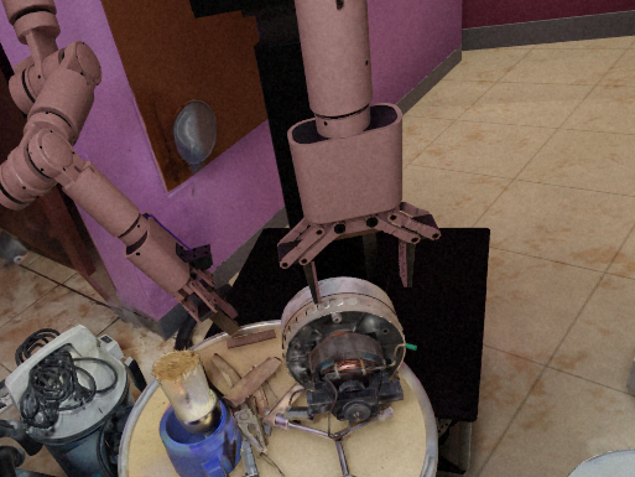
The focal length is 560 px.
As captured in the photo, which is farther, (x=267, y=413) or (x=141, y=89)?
(x=141, y=89)

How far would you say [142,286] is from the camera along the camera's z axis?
5.248 ft

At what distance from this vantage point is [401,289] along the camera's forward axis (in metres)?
1.282

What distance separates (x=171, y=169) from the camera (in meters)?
1.607

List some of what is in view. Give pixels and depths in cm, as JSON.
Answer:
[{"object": "round bristle brush", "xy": [183, 376], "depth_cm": 58.7}, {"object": "motor", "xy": [328, 350], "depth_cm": 63.8}]

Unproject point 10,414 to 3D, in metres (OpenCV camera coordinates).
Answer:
(-0.934, 0.535, 1.524)

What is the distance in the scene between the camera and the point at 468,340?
1133 millimetres

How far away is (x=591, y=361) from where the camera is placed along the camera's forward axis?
147.2 cm

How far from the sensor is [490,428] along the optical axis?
1337mm

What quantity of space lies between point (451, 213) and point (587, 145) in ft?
2.001

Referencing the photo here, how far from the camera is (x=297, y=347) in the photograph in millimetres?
665

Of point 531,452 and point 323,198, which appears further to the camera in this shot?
point 531,452

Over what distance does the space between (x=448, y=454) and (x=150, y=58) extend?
1.215m

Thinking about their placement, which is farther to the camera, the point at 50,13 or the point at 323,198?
the point at 50,13

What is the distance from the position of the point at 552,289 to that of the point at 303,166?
1.403 m

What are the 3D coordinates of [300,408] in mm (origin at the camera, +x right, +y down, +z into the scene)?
(-22, 198, 638)

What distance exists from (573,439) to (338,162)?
1097 mm

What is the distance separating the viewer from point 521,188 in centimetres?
214.6
